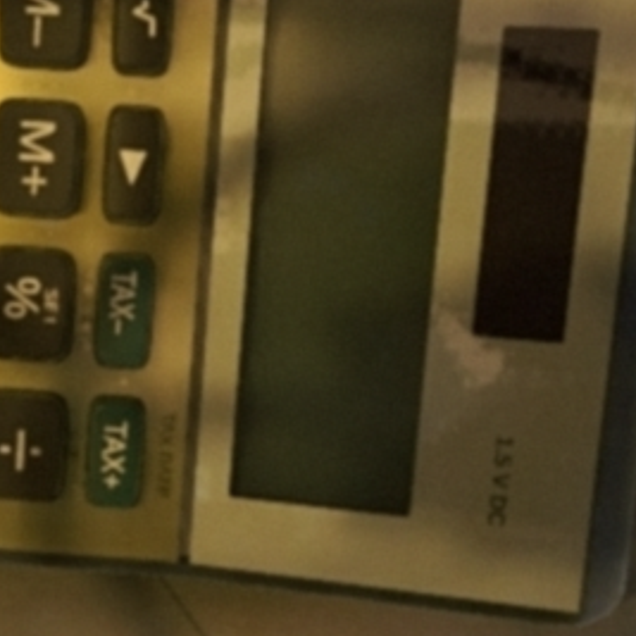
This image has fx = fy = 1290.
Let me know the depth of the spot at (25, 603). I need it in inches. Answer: About 6.9 inches from the camera.
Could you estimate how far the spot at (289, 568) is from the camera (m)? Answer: Somewhere near 0.160 meters.
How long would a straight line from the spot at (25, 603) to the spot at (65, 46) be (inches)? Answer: About 3.0 inches.
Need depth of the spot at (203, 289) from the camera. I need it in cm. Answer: The camera is 16.1 centimeters from the spot at (203, 289).
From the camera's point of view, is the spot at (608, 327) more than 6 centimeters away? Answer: Yes
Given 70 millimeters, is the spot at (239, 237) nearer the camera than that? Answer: No
